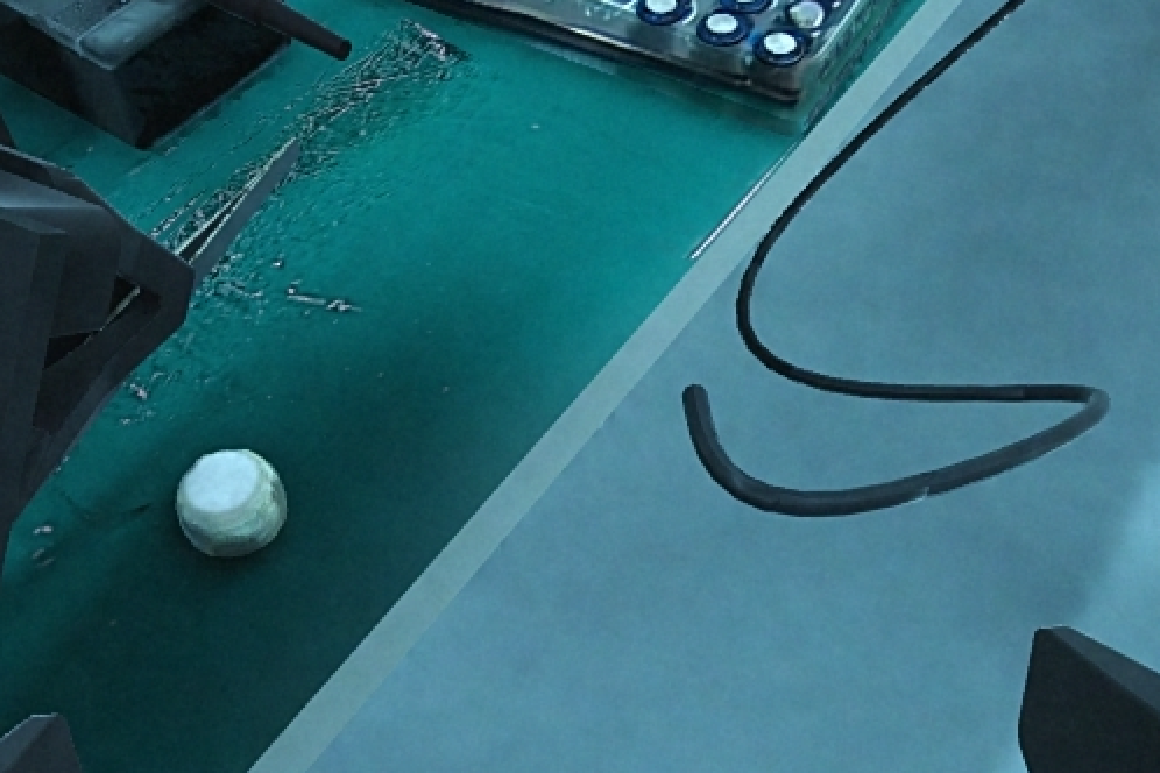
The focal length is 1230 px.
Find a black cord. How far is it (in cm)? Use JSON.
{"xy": [702, 408], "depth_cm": 24.5}
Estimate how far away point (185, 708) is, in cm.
26.7
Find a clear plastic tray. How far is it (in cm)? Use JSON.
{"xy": [602, 38], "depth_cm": 40.1}
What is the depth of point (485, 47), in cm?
41.3
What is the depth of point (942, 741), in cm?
100.6
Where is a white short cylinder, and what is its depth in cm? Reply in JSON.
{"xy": [217, 513], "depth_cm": 28.4}
